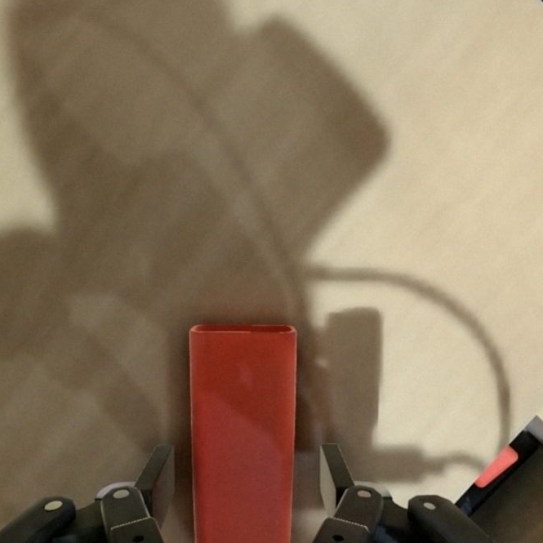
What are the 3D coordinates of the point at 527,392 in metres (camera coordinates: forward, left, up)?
(0.182, -0.114, -0.054)

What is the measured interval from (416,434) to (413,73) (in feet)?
0.51

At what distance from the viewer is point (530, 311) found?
182 mm

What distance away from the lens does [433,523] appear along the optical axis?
110 millimetres

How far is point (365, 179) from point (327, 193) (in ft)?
0.06

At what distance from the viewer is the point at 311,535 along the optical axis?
18.0cm

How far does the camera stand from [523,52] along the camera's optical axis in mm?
180

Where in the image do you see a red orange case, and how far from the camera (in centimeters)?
[254, 450], 15.8 centimeters

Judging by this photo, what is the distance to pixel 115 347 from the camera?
0.575ft

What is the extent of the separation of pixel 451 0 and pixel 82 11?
0.499 feet

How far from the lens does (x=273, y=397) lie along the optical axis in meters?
0.16

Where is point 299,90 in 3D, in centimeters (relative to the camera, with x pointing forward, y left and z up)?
(17.6, -1.1, 7.5)

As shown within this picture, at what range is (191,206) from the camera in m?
0.17

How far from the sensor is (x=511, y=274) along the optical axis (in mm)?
181

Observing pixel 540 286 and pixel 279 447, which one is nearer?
pixel 279 447

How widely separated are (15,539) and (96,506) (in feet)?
0.09

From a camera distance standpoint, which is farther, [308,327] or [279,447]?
[308,327]
